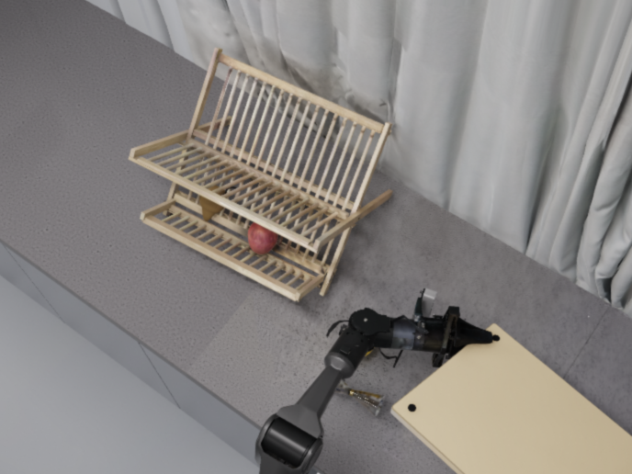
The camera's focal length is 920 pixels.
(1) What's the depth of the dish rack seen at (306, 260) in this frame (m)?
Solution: 1.94 m.
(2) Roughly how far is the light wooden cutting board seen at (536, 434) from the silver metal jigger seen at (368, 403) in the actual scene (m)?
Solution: 0.38 m.
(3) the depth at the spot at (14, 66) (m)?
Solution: 2.30 m.
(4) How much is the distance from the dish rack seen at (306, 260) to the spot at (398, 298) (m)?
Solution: 0.21 m.
